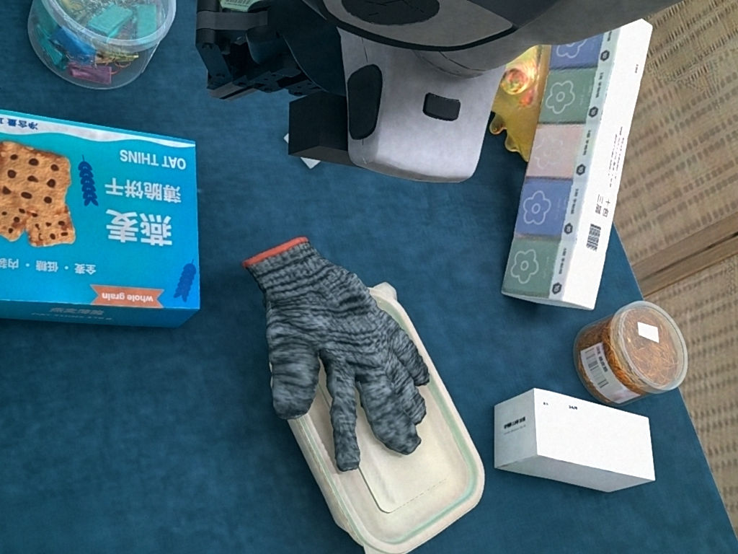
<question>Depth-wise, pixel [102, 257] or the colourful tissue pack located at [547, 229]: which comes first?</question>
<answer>pixel [102, 257]</answer>
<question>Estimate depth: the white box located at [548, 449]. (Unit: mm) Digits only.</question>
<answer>716</answer>
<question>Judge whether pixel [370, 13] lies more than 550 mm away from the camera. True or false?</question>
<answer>false</answer>
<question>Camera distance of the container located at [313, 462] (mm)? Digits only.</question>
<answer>622</answer>
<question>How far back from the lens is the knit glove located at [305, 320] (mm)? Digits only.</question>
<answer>619</answer>
